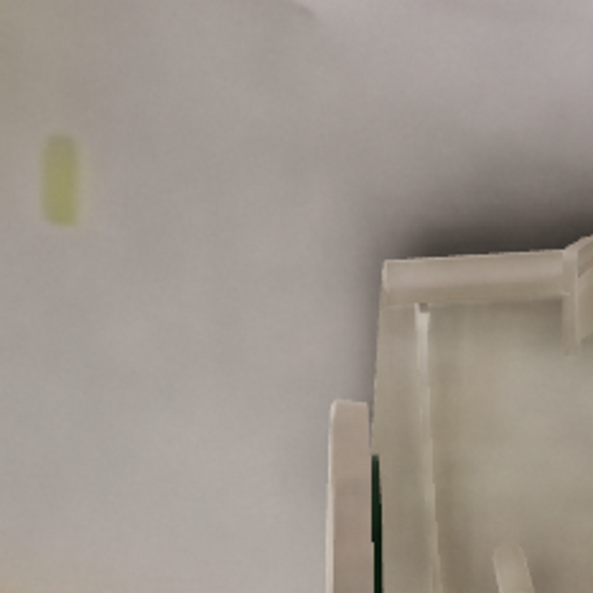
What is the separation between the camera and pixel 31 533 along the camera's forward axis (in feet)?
0.621

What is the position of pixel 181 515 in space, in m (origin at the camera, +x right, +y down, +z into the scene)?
(-0.020, 0.038, 0.186)

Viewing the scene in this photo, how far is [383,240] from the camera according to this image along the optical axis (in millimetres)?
162

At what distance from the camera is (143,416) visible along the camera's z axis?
7.02 inches

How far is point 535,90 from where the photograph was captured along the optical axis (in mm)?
151

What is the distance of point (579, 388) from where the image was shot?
6.60 inches

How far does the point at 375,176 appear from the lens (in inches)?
6.22

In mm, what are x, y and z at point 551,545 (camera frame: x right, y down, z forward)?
(42, 41, 171)

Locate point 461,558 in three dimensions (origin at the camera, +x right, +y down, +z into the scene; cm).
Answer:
(2.7, 4.2, 17.2)

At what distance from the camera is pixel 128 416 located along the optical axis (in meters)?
0.178

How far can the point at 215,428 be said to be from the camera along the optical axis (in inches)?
7.03

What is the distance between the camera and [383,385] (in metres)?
0.169

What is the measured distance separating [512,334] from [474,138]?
3.3 centimetres

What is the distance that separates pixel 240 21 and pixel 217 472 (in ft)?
0.257
